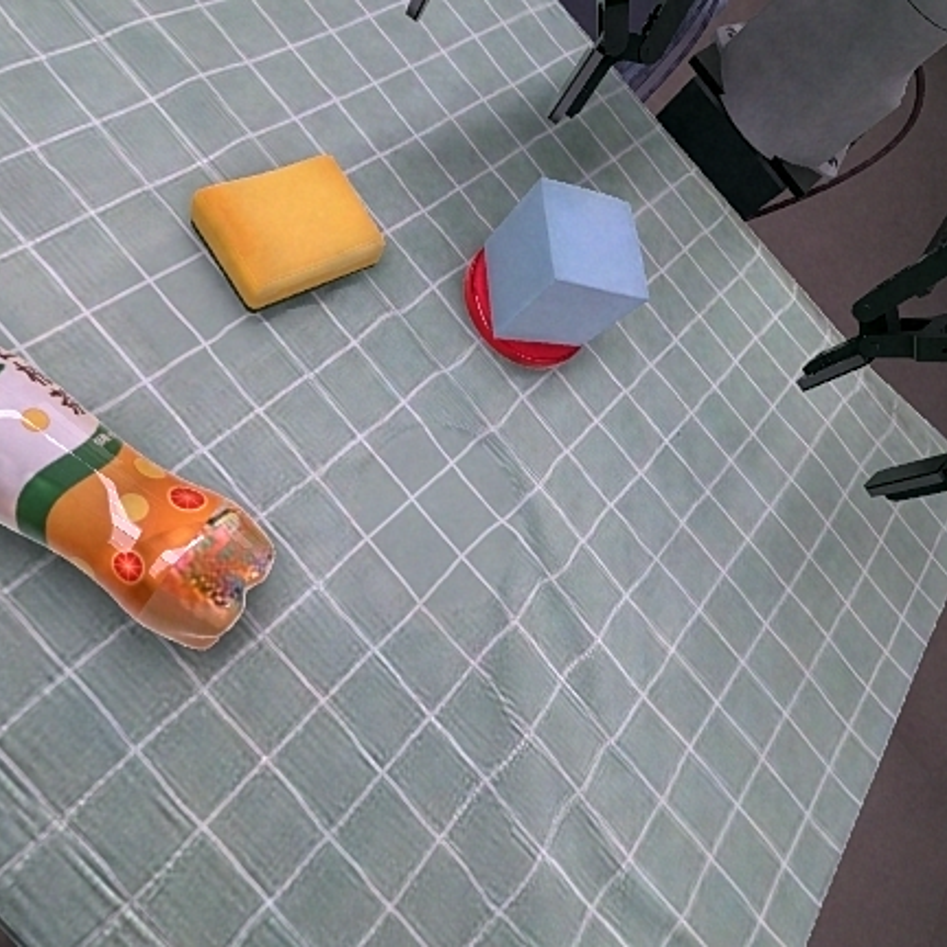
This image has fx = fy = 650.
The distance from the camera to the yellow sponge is 14 inches.
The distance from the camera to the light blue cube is 15 inches.
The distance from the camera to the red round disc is 17 inches.
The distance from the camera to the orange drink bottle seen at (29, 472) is 10 inches.
